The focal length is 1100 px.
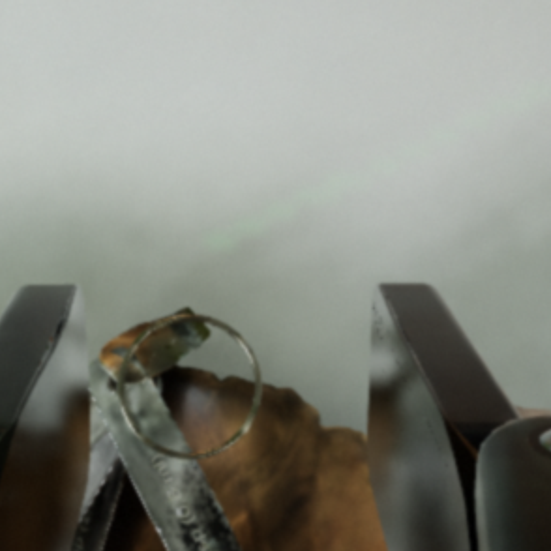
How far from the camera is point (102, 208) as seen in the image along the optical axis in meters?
0.322

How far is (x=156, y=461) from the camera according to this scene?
0.766 feet

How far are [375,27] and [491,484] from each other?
0.277 metres

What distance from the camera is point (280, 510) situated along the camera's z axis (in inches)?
9.33

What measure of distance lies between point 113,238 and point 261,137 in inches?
2.07

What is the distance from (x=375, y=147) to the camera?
316mm

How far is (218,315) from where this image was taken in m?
0.304

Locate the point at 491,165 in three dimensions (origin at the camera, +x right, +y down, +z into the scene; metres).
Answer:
(0.060, -0.031, 0.308)

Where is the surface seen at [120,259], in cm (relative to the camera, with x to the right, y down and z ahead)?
(-4.4, -0.5, 31.5)

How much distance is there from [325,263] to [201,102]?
0.066m

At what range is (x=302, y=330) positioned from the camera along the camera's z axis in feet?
0.979

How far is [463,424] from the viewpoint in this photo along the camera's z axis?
81 mm

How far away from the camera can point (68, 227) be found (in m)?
0.321
